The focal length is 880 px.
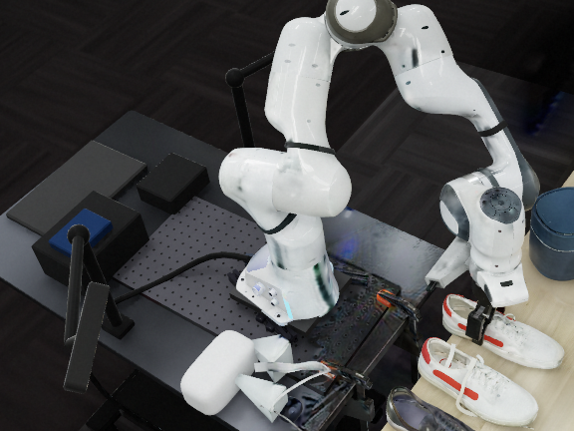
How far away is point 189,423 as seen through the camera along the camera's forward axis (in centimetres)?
247.6

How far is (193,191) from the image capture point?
7.106 ft

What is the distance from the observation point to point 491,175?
1.573 meters

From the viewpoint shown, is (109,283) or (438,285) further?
(109,283)

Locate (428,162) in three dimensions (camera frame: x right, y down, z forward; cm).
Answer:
(53.8, -20.4, 337.7)

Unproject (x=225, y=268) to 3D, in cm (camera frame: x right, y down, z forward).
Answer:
(-13.9, 12.1, 199.4)

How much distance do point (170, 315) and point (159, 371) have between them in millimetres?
146

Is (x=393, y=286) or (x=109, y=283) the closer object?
(x=393, y=286)

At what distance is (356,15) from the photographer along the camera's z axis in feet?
4.850

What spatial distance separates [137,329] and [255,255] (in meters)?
0.314

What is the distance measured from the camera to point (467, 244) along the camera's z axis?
165.6 cm

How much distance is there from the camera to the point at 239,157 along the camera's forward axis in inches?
63.66

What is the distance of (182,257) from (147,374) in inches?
12.20

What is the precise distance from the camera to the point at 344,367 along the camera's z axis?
5.689 ft

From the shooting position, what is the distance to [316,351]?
1804mm

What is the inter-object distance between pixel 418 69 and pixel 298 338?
62.4 centimetres

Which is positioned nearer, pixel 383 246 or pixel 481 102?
pixel 481 102
